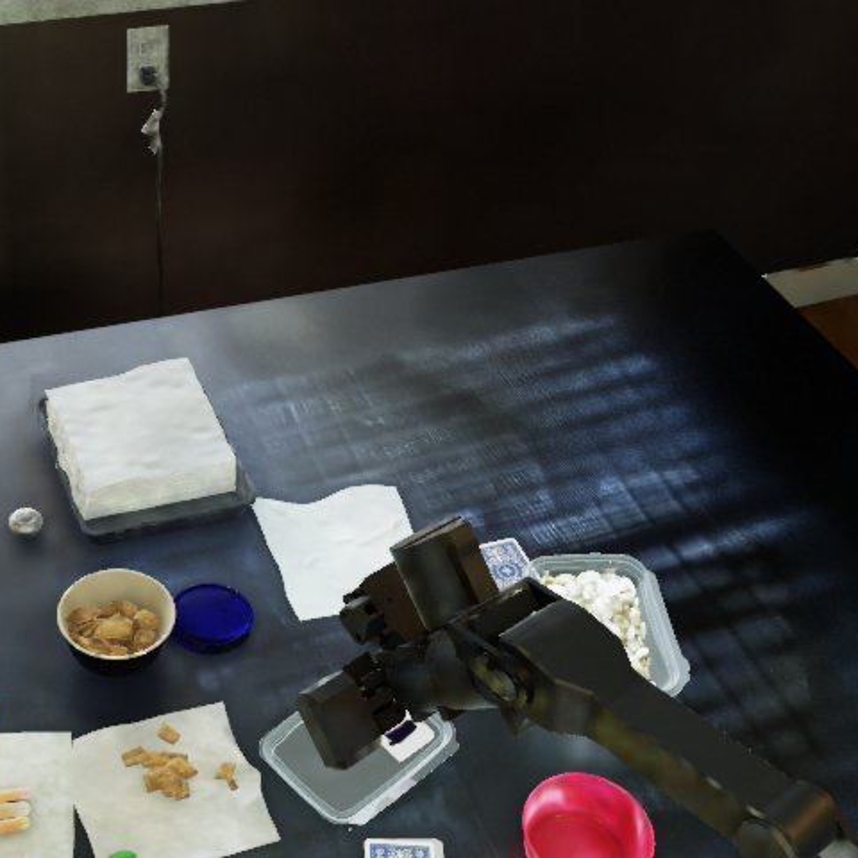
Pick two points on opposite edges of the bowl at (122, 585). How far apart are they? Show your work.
Actual size ≈ 11.3 cm
Edge pixels: (57, 623), (175, 623)
Size in the image = 175 − 57 = 118 px
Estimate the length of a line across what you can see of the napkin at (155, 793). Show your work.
Actual size ≈ 17.1 cm
Edge pixels: (77, 811), (259, 770)
Size in the image = √((259 − 77)² + (811 − 770)²) = 187 px
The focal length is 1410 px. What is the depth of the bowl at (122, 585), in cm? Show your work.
Distance from the camera = focal length × actual size / size in the image = 1410 × 11.3 / 118 = 135.0 cm
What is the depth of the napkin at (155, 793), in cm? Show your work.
Distance from the camera = focal length × actual size / size in the image = 1410 × 17.1 / 187 = 128.9 cm
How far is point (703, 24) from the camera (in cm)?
262.4
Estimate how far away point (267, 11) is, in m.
2.218
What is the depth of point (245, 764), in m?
1.330
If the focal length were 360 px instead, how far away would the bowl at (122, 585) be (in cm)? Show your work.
Distance from the camera = focal length × actual size / size in the image = 360 × 11.3 / 118 = 34.5 cm
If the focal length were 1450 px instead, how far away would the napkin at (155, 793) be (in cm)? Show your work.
Distance from the camera = focal length × actual size / size in the image = 1450 × 17.1 / 187 = 132.6 cm
